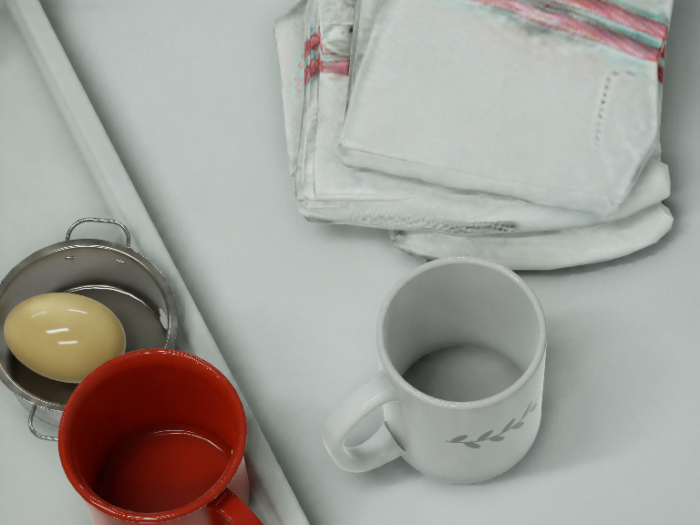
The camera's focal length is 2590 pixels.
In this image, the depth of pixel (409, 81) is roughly 1.33 metres.
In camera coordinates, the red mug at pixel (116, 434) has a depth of 1.31 metres.
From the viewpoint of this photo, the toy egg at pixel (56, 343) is 1.30 metres away.
